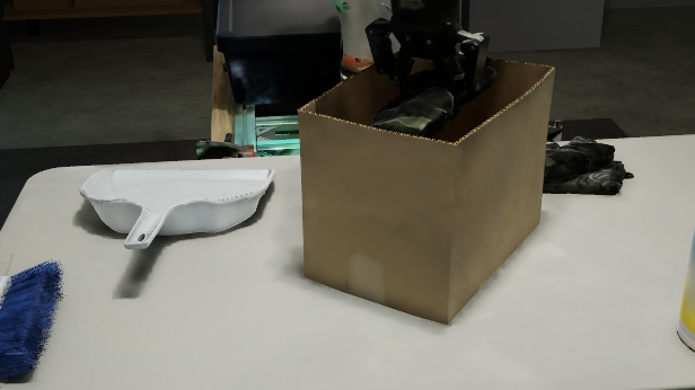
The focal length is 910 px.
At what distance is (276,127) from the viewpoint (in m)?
1.782

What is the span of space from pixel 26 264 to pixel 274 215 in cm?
31.6

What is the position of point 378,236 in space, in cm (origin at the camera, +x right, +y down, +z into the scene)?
(3.3, 4.4, 98.4)

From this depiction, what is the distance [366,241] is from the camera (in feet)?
3.272

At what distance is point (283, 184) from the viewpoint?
1307mm

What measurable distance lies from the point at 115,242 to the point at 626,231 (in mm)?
651

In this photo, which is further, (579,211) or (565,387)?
(579,211)

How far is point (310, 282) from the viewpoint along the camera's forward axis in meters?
1.069

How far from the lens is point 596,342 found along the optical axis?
0.952 metres

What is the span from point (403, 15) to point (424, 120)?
0.365 feet

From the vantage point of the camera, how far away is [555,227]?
1.177 metres

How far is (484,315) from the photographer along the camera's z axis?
1.001 metres

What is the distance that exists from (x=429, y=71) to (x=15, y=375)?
555 millimetres

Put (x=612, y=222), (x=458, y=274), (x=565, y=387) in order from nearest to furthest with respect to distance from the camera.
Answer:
(x=565, y=387) < (x=458, y=274) < (x=612, y=222)

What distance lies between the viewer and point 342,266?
3.386ft

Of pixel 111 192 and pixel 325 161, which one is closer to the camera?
pixel 325 161

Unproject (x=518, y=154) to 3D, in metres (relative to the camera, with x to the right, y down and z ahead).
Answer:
(0.196, -0.046, 1.043)
